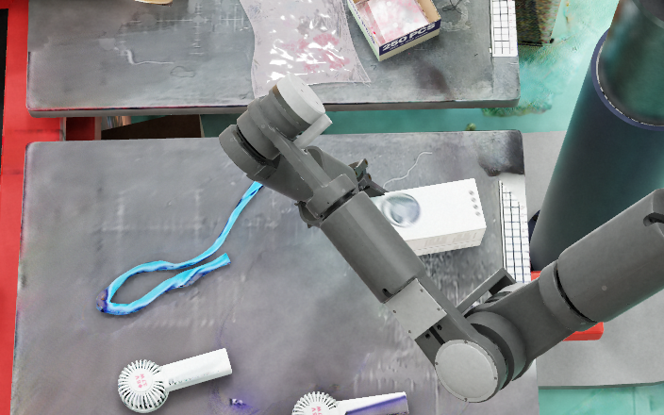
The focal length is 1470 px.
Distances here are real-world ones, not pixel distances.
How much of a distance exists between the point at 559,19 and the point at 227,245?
49.94 inches

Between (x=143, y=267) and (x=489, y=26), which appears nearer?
(x=143, y=267)

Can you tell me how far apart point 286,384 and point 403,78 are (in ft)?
1.44

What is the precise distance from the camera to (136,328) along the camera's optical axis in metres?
1.82

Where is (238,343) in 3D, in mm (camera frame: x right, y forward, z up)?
(-116, 1813, -169)

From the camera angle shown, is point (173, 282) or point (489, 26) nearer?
point (173, 282)

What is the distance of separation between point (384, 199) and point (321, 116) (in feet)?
1.04

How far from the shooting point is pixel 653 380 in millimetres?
2614

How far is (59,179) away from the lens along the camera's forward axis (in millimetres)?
1895

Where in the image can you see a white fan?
[176, 373]

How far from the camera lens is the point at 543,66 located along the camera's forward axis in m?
2.87

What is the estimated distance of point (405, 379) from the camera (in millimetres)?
1794

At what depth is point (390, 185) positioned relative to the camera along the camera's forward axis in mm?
1887

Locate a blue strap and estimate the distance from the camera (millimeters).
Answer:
(182, 277), 1838 millimeters

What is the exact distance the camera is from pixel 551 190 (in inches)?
94.46

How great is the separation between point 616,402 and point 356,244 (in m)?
1.29

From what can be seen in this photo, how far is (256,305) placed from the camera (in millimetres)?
1831

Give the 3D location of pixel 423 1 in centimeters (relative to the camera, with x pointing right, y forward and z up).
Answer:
(12.0, 195.8, 27.3)
